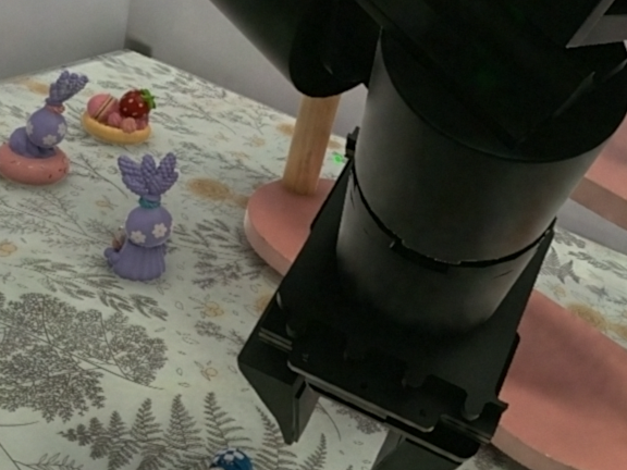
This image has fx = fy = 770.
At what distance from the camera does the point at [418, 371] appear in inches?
9.4 inches
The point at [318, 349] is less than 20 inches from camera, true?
yes
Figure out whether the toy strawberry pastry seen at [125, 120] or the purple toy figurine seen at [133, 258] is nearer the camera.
the purple toy figurine
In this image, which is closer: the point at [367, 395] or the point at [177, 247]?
the point at [367, 395]
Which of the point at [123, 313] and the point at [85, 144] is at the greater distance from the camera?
the point at [85, 144]
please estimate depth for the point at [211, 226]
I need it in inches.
25.7 inches
